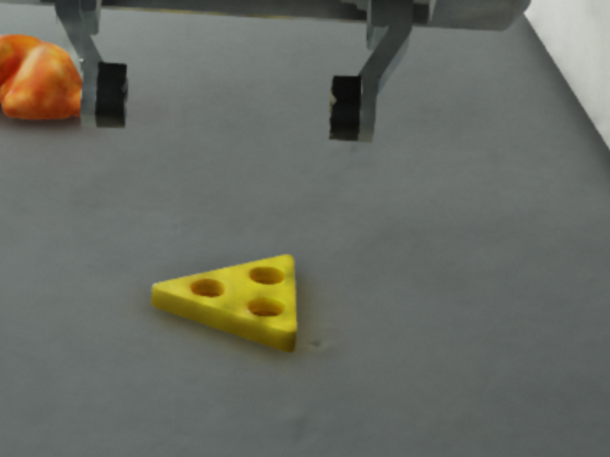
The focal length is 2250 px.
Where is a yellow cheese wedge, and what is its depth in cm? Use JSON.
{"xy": [230, 295], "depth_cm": 73.8}
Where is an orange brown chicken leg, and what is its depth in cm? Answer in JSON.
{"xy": [20, 76], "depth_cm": 87.7}
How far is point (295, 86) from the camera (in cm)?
91.5
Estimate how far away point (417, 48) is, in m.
0.96
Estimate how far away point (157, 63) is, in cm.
93.2
